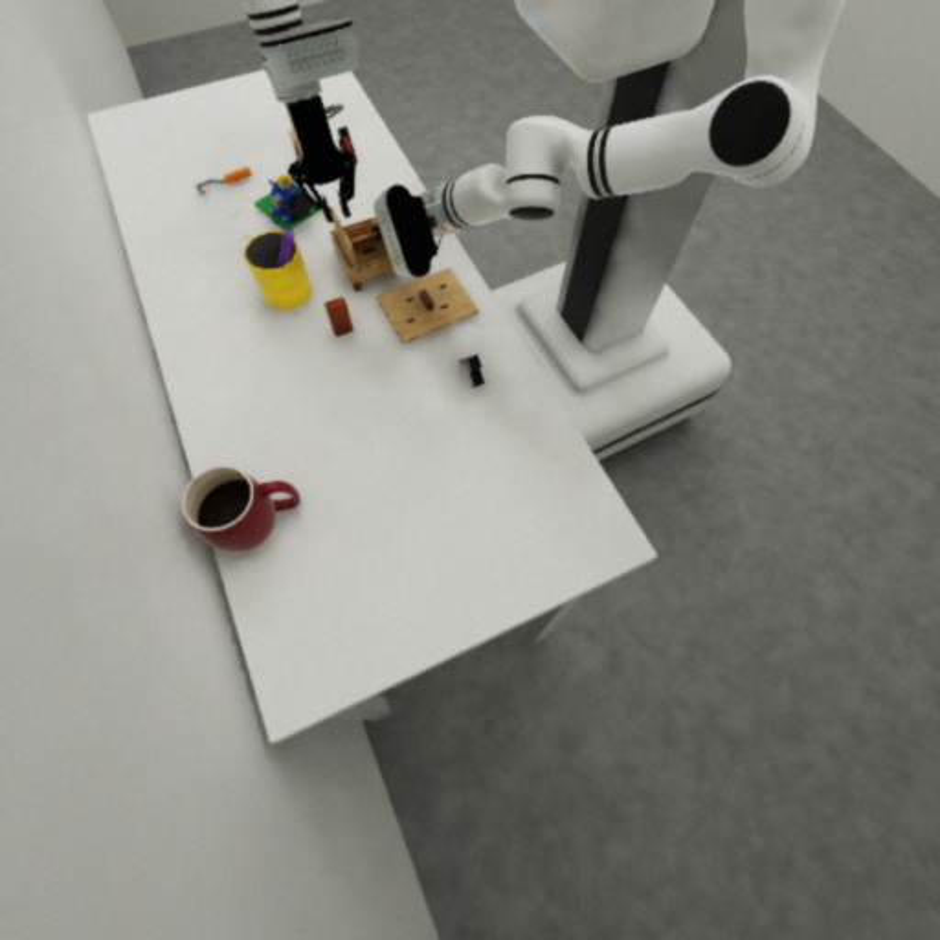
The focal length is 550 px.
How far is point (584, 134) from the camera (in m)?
0.517
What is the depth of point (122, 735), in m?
0.367
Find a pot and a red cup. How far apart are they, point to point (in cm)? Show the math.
Pot: pixel (265, 256), depth ~ 82.3 cm
Red cup: pixel (237, 522), depth ~ 60.7 cm
Difference in the image plane ~ 37.8 cm
Depth difference = 82.3 - 60.7 = 21.6 cm
Distance = sqrt(difference in the image plane**2 + depth difference**2) = sqrt(37.8**2 + 21.6**2) = 43.5 cm
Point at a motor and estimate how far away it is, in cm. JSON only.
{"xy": [294, 197], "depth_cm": 87.1}
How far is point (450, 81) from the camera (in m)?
2.304
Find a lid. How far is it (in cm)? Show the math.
Pixel: (447, 302)
Edges: (389, 320), (464, 289)
Span in the image = sqrt((464 - 389)**2 + (320 - 289)**2) = 81 px
Actual span ~ 12.6 cm
Depth = focal length * actual span / span in the image = 550 * 12.6 / 81 = 85.6 cm
